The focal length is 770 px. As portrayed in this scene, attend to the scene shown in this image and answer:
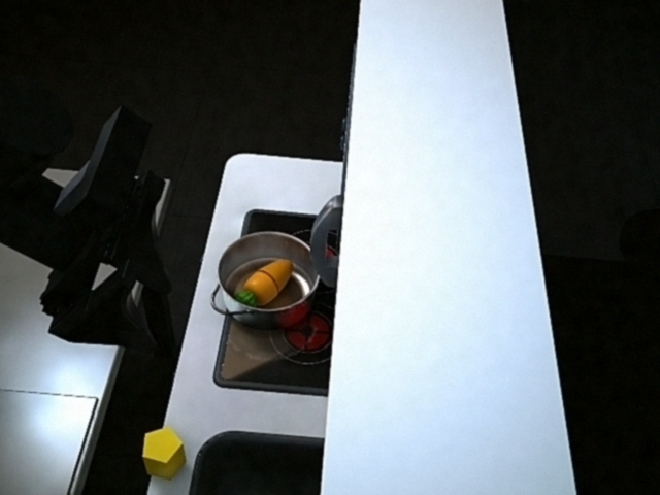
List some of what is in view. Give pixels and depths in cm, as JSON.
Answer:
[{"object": "orange toy food", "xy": [283, 267], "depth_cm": 93.7}, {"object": "yellow block", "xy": [162, 444], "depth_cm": 77.1}]

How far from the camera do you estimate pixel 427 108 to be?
1.883 feet

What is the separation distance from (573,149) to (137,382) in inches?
50.06

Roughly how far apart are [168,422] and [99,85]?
1.479 meters

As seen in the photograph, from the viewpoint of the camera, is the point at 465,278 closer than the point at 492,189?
Yes

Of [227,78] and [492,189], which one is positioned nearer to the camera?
[492,189]

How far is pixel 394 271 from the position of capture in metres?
0.466

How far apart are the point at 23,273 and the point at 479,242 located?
82.3 cm

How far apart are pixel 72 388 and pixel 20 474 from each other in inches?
4.94

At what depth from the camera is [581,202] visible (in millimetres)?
1901

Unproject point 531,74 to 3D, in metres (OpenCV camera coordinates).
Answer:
(0.595, -0.510, 2.249)

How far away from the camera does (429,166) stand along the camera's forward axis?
0.531 m

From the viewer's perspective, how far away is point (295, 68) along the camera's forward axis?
219.7 cm

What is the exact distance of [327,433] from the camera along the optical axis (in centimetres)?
39.2

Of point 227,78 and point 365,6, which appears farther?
point 227,78

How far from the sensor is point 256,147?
6.440 feet

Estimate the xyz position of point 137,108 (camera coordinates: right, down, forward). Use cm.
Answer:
(-50.7, -36.6, 203.7)

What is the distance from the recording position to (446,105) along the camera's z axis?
57.8cm
